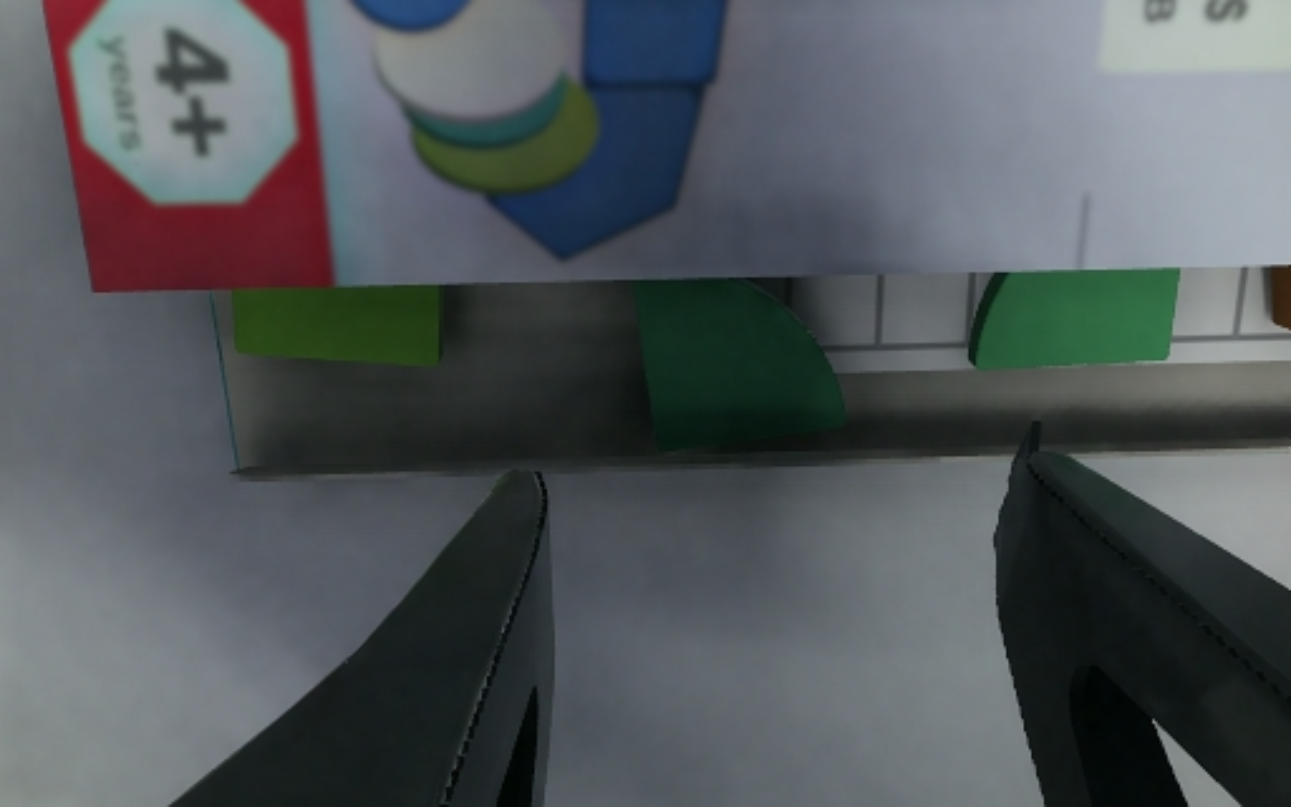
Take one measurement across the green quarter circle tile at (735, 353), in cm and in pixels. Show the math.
True span ≈ 2.2 cm
Edges: (645, 367), (816, 342)
Span in the image = √((816 - 645)² + (367 - 342)²) = 173 px
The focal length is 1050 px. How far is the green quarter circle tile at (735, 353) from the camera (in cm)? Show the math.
Distance from the camera = focal length · true span / span in the image = 1050 · 2.2 / 173 = 13.4 cm
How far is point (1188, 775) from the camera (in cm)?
16.6
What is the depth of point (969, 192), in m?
0.11
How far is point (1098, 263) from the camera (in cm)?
10.8
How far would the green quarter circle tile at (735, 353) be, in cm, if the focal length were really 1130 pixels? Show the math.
Distance from the camera = focal length · true span / span in the image = 1130 · 2.2 / 173 = 14.4 cm
